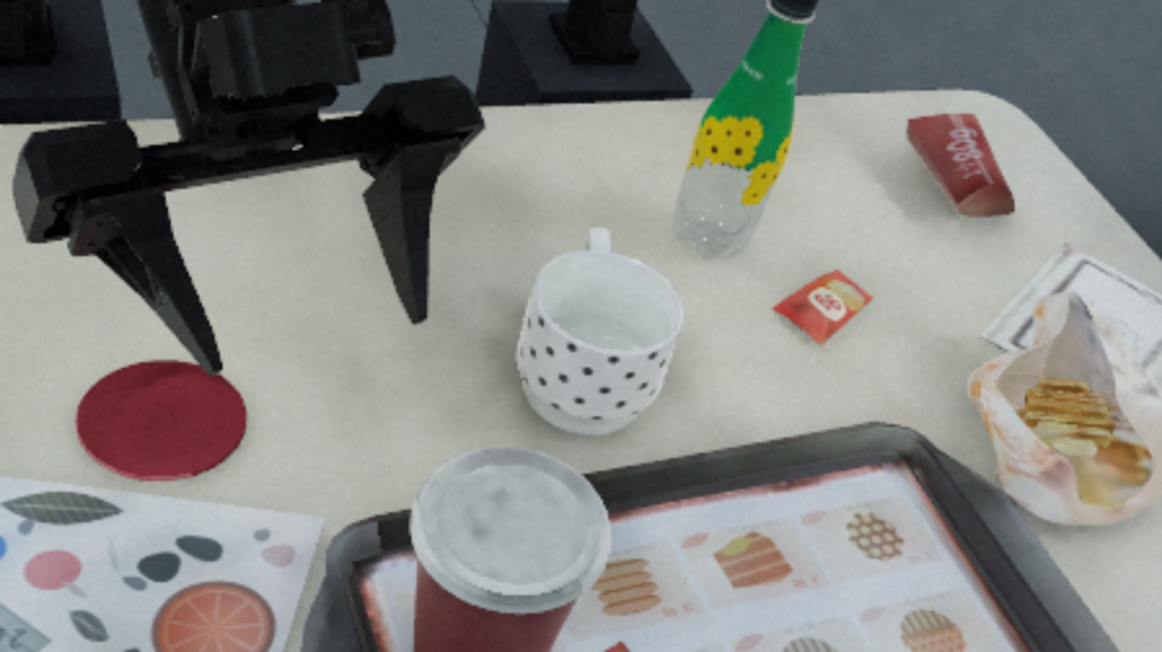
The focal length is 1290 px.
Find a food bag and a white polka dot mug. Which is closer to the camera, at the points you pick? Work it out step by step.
Food bag: at (1145, 425), depth ~ 82.6 cm
White polka dot mug: at (609, 366), depth ~ 73.9 cm
Depths: 73.9 < 82.6
Closer: white polka dot mug
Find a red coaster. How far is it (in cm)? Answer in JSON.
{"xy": [164, 433], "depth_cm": 71.4}
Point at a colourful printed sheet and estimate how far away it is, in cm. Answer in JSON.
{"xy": [102, 601], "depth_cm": 63.5}
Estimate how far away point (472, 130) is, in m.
0.57
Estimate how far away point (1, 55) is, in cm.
90.7
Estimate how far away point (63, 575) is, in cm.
64.0
